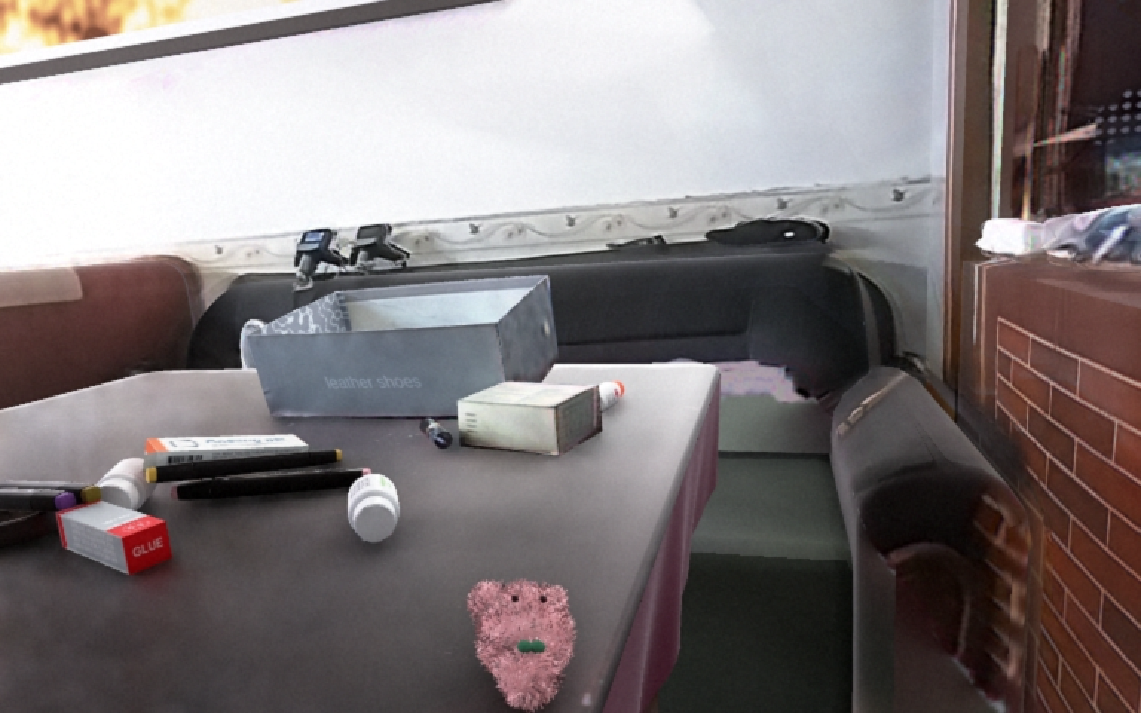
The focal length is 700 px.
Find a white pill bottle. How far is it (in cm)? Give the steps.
Location: (372, 498)
Endpoints: (347, 508), (399, 508)
Apparent size = 399 - 347 = 52 px
Real size ~ 3.3 cm
Distance from the camera = focal length * real size / apparent size = 700 * 3.3 / 52 = 44.4 cm
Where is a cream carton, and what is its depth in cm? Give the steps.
Location: (496, 427)
Endpoints: (457, 415), (601, 421)
Apparent size = sqrt((601 - 457)**2 + (421 - 415)**2) = 144 px
Real size ~ 13.3 cm
Distance from the camera = focal length * real size / apparent size = 700 * 13.3 / 144 = 64.7 cm
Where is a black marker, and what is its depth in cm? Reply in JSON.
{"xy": [330, 477], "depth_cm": 55.7}
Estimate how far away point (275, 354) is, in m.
0.773
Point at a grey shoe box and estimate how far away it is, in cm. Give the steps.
Location: (363, 358)
Endpoints: (255, 365), (556, 342)
Apparent size = sqrt((556 - 255)**2 + (365 - 342)**2) = 302 px
Real size ~ 34.1 cm
Distance from the camera = focal length * real size / apparent size = 700 * 34.1 / 302 = 79.0 cm
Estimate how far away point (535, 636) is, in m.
0.294
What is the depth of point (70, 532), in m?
0.472
